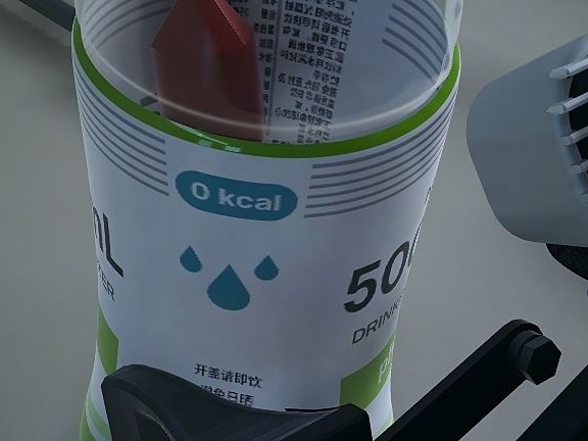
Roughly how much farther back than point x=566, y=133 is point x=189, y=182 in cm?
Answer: 12.1 cm.
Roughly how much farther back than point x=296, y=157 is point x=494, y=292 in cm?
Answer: 18.3 cm.
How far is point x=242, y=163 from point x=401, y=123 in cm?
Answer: 2.9 cm.
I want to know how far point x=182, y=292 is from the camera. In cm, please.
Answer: 34.4 cm.
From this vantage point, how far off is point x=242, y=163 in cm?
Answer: 31.2 cm.
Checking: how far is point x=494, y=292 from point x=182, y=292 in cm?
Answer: 16.8 cm.
